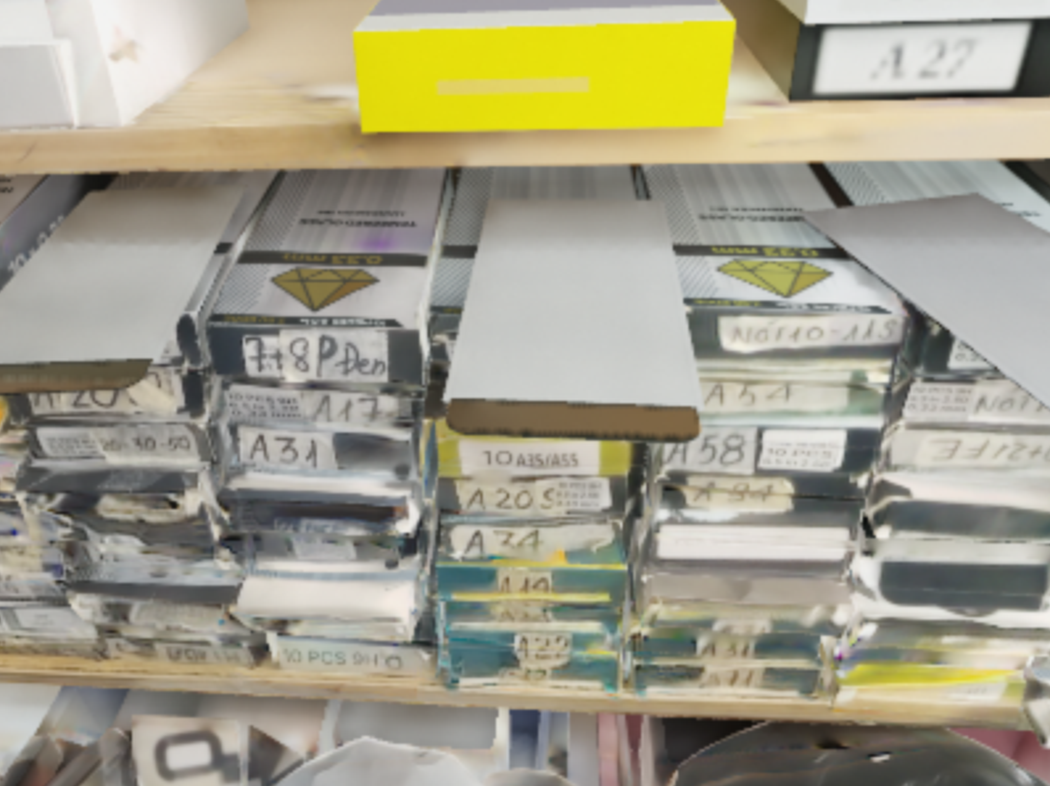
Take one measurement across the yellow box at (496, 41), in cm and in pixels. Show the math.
Actual size ~ 13.3 cm
Edges: (353, 44), (733, 38)
Size in the image = sqrt((733 - 353)**2 + (44 - 38)**2) = 380 px
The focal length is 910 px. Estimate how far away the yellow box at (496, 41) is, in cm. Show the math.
Depth = focal length * actual size / size in the image = 910 * 13.3 / 380 = 31.9 cm
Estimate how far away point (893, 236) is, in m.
0.41
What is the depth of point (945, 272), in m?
0.38
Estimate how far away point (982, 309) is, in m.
0.35
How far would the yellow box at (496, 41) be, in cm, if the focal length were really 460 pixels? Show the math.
Depth = focal length * actual size / size in the image = 460 * 13.3 / 380 = 16.1 cm
